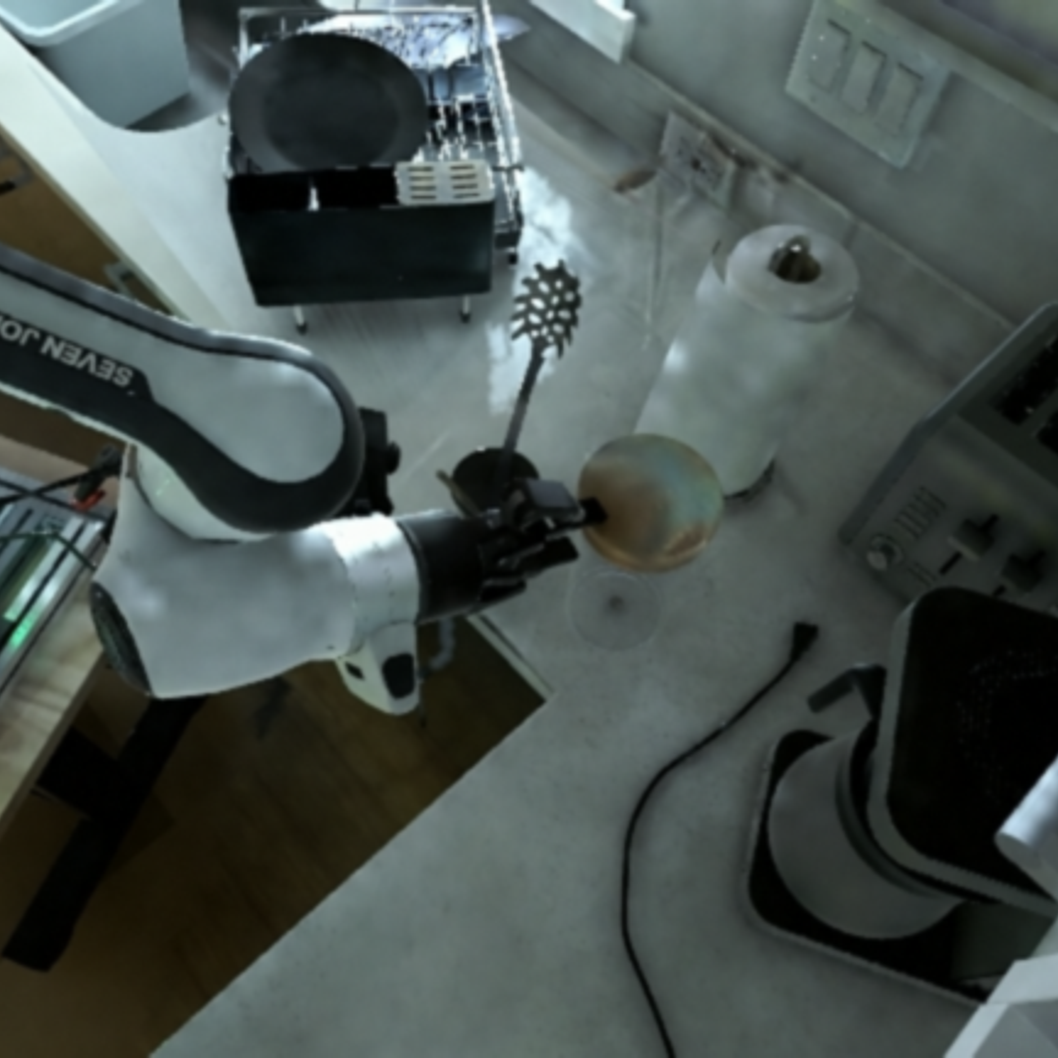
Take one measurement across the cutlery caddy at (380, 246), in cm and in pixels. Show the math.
Actual size ≈ 26.7 cm
Edge pixels: (240, 256), (494, 238)
Apparent size = sqrt((494 - 240)^2 + (256 - 238)^2) = 255 px
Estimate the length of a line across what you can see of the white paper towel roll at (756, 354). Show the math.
Actual size ≈ 13.2 cm
Edge pixels: (683, 318), (812, 383)
Apparent size = sqrt((812 - 683)^2 + (383 - 318)^2) = 144 px
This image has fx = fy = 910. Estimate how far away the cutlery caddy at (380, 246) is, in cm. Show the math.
Depth = focal length * actual size / apparent size = 910 * 26.7 / 255 = 95.3 cm
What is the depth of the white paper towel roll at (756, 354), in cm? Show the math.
Depth = focal length * actual size / apparent size = 910 * 13.2 / 144 = 83.4 cm
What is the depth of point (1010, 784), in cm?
50.6
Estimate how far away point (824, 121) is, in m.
1.044
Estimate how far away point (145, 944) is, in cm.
156.7
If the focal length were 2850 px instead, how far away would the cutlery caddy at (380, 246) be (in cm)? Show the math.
Depth = focal length * actual size / apparent size = 2850 * 26.7 / 255 = 298.4 cm
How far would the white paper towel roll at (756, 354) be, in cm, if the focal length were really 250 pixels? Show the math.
Depth = focal length * actual size / apparent size = 250 * 13.2 / 144 = 22.9 cm
